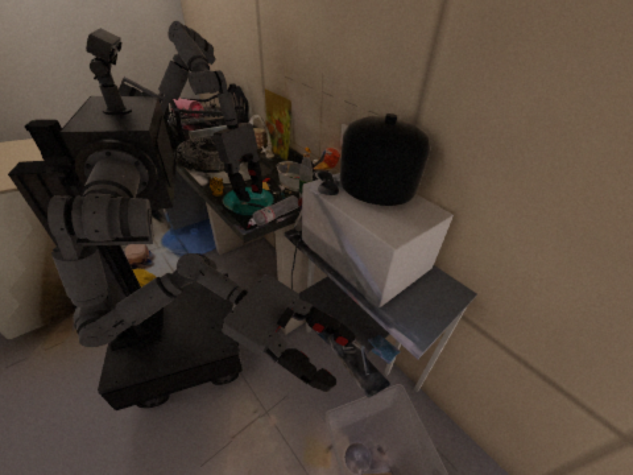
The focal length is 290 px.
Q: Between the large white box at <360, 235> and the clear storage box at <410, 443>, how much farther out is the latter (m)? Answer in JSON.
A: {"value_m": 0.47}
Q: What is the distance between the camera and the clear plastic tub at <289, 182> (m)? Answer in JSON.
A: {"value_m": 1.50}
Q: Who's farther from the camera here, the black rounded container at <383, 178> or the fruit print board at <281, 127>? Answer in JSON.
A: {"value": "fruit print board"}
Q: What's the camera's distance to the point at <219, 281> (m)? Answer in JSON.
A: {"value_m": 0.76}
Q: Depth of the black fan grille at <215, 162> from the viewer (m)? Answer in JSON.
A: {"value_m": 1.63}
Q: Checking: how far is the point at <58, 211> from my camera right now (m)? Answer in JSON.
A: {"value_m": 0.62}
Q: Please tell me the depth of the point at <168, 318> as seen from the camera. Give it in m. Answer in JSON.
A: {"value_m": 1.51}
